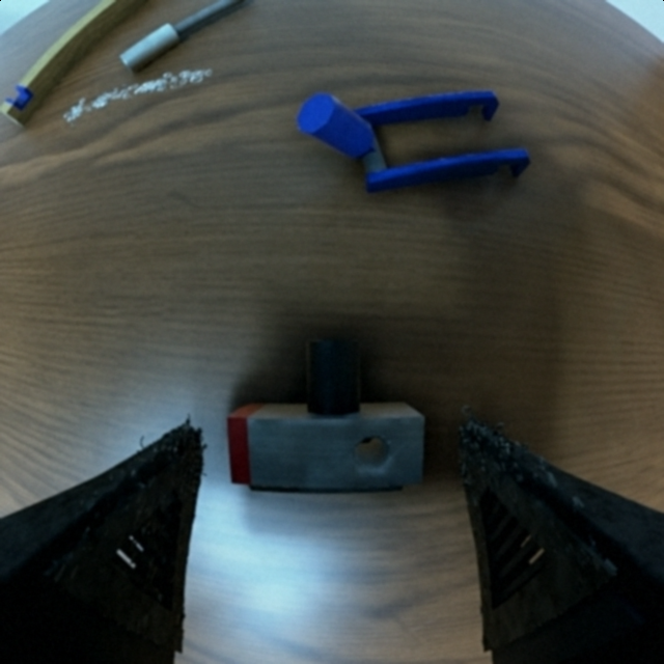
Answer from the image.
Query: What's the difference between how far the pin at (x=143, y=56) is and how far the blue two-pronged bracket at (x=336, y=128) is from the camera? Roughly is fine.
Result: 3 cm
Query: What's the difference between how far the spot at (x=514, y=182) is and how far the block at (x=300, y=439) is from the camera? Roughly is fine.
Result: 3 cm
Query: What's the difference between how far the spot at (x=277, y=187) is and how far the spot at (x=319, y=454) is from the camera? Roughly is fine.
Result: 3 cm
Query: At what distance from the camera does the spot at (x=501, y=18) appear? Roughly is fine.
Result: 11 cm
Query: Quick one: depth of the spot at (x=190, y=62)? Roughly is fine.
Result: 11 cm
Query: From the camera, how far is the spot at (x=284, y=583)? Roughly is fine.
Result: 9 cm
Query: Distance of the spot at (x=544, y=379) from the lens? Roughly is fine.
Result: 10 cm
